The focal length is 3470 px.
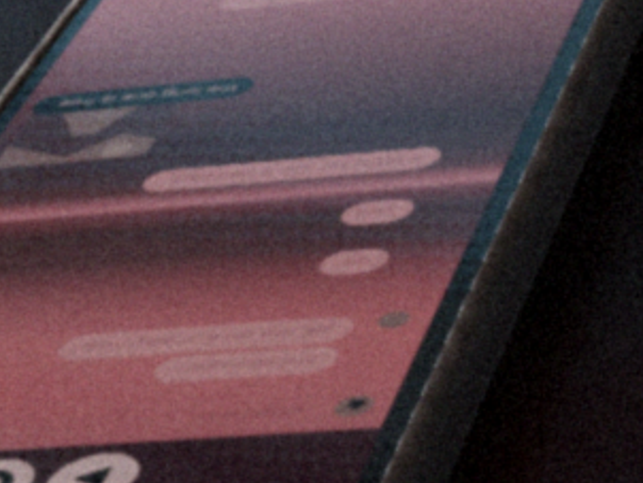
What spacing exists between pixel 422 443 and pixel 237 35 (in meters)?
0.111

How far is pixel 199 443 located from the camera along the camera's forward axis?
1.092ft

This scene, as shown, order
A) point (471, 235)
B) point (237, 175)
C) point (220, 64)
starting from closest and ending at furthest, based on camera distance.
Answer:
point (471, 235) < point (237, 175) < point (220, 64)

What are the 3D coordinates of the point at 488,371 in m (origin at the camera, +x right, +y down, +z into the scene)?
(0.017, 0.013, 0.345)

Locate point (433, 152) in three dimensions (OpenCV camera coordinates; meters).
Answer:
(0.012, -0.010, 0.381)

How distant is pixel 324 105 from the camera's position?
0.399m

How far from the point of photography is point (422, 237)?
1.188 feet

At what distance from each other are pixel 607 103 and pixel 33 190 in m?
0.066

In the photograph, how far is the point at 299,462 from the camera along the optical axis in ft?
1.067

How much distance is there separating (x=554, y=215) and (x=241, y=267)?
0.113ft

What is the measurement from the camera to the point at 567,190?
0.378 meters

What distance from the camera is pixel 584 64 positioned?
392 millimetres

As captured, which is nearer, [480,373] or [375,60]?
[480,373]

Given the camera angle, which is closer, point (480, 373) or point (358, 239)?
point (480, 373)

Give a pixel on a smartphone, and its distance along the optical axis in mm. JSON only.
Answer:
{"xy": [47, 367], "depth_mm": 355}

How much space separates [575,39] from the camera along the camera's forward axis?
1.313 ft

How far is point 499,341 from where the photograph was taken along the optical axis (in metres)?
0.350

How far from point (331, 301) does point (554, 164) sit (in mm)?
35
